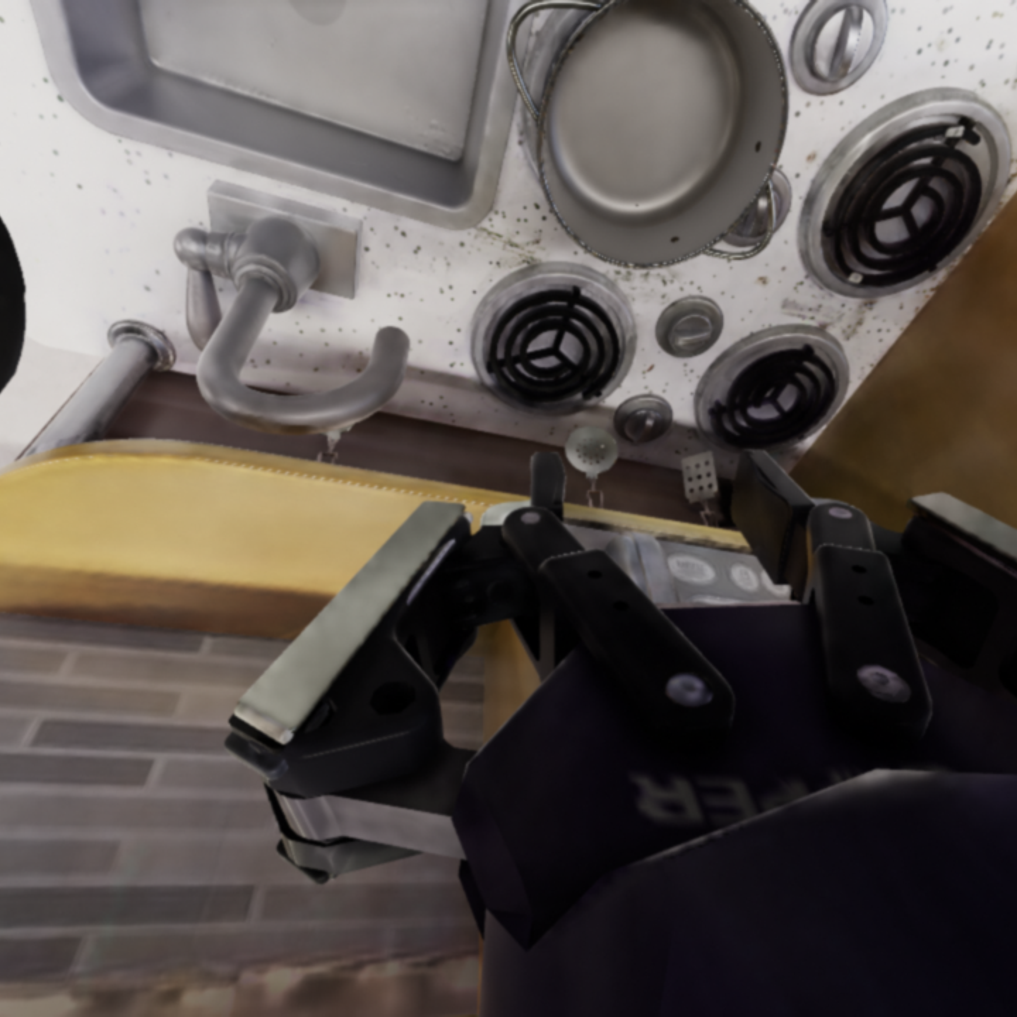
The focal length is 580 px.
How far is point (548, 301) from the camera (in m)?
0.426
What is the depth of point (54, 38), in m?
0.314
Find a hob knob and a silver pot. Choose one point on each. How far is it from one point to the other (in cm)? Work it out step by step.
Hob knob: at (856, 27), depth ≈ 31.8 cm
Silver pot: at (678, 129), depth ≈ 34.8 cm
Difference across the image ≈ 9.8 cm
Depth difference = 34.8 − 31.8 = 3.0 cm
Total distance = √(difference across the image² + depth difference²) = √(9.8² + 3.0²) = 10.2 cm
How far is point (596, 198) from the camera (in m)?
0.373
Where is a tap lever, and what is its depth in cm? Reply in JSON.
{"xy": [201, 252], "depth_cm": 35.2}
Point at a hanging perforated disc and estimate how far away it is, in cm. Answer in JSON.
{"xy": [599, 434], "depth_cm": 46.6}
